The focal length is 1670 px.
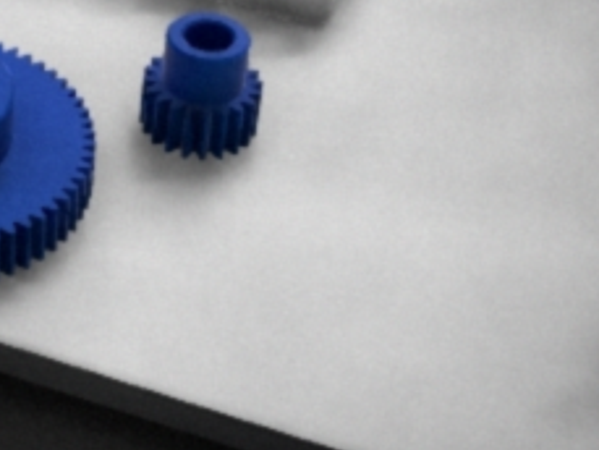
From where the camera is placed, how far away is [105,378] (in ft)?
0.879

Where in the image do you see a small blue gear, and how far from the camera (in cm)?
(200, 66), 30.2 cm

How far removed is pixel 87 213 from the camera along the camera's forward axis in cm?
29.7

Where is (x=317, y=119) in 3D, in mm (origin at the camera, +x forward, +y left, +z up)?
(327, -4, 21)

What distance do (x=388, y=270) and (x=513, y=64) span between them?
0.242 ft

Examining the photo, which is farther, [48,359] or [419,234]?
[419,234]

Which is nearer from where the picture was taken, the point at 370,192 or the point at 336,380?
the point at 336,380

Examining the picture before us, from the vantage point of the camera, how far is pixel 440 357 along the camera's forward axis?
0.282 metres

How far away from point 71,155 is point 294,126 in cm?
5.1

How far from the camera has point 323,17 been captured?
0.350 metres

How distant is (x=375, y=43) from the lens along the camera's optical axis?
0.349 m

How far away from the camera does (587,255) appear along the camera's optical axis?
0.307 metres

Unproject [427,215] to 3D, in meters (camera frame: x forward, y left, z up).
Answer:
(0.309, -0.024, 0.002)

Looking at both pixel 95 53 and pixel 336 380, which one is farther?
pixel 95 53

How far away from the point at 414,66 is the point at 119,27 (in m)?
0.061

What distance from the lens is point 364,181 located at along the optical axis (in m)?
0.314

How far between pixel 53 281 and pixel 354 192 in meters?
0.062

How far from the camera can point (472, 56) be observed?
35.0 cm
